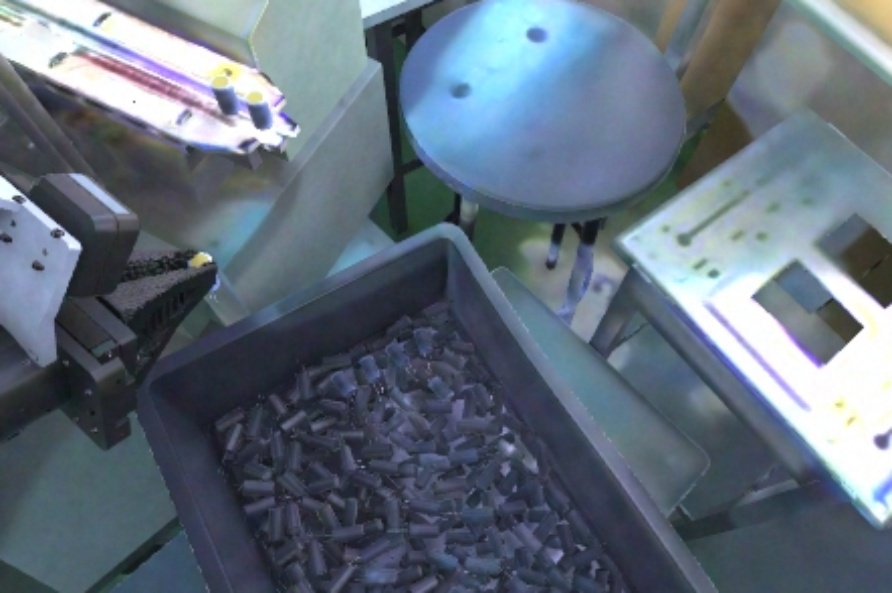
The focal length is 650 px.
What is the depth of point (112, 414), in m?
0.303
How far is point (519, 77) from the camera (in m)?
0.766
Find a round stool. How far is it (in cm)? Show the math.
Position in the image: (511, 103)
Edge pixels: (409, 53), (639, 200)
Apparent size = sqrt((639 - 409)^2 + (200 - 53)^2) = 273 px
Physical size: about 32.4 cm
Depth = focal length * physical size / apparent size = 650 * 32.4 / 273 = 77.1 cm
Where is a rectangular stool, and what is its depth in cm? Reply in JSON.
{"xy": [846, 406], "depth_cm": 61.2}
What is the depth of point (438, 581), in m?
0.576
